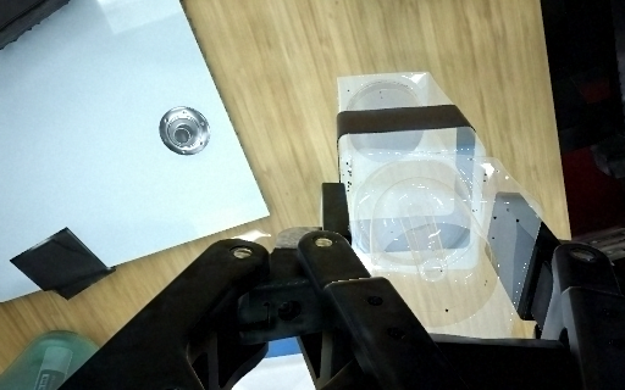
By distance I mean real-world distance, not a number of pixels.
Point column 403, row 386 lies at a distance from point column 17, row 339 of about 410 millimeters.
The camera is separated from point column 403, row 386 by 76 millimeters.
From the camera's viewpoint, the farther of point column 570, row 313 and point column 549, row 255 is point column 549, row 255.
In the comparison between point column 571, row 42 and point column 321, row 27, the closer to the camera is point column 321, row 27.
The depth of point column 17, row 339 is 403 millimeters.
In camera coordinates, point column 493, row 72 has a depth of 331 millimeters.
